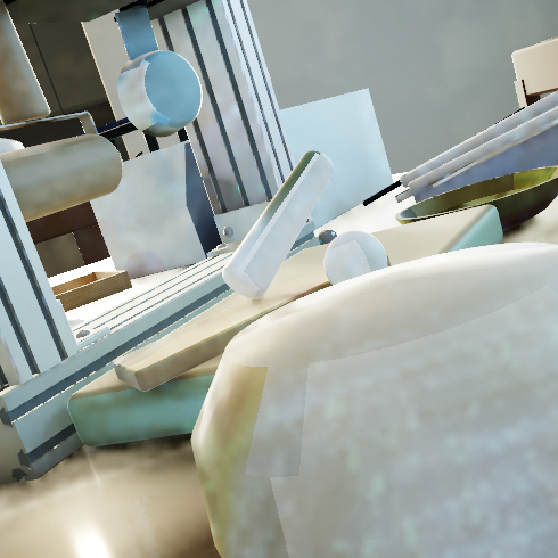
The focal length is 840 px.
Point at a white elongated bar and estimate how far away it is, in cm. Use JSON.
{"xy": [272, 247], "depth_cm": 51.0}
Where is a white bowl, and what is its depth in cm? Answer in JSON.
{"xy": [420, 517], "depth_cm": 21.0}
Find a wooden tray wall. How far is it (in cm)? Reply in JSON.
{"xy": [93, 294], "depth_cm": 117.3}
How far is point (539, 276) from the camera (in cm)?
24.0
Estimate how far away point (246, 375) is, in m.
0.24
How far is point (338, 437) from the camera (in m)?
0.22
